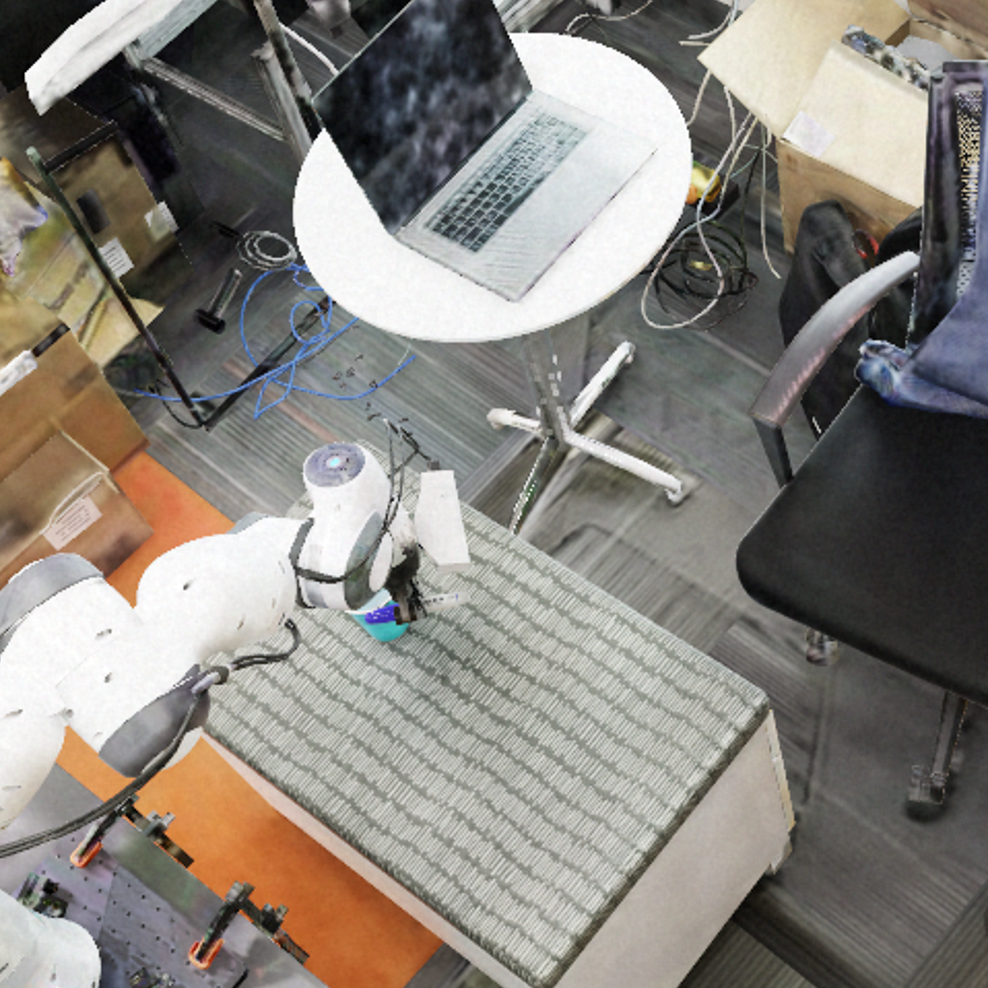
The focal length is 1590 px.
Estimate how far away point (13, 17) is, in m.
3.203
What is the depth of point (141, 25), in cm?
255.9
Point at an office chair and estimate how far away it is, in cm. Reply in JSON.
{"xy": [904, 551], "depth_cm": 220.2}
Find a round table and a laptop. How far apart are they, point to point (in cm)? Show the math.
Round table: pixel (339, 254), depth ~ 233.5 cm
Laptop: pixel (518, 199), depth ~ 231.6 cm
Offset across the image ~ 27.5 cm
Depth offset = 233.5 - 231.6 = 1.9 cm
Straight-line distance = sqrt(offset across the image**2 + depth offset**2) = sqrt(27.5**2 + 1.9**2) = 27.6 cm
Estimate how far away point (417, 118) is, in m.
2.283
